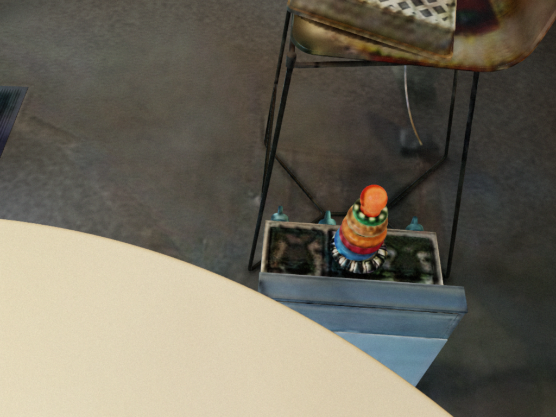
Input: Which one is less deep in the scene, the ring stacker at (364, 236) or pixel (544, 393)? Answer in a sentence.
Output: It's the ring stacker at (364, 236).
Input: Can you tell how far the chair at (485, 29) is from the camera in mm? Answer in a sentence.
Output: I'd estimate 1055 mm.
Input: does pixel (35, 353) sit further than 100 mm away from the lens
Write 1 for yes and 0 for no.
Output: 1
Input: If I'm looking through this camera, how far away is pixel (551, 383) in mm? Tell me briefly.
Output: 1398 mm or so.
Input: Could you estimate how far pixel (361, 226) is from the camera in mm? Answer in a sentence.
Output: That's 1045 mm.
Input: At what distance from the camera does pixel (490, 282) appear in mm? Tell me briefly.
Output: Approximately 1567 mm.
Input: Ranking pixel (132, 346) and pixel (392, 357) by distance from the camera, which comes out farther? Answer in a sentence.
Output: The more distant is pixel (392, 357).
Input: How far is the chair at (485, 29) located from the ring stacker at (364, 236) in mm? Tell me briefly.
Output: Looks like 449 mm.
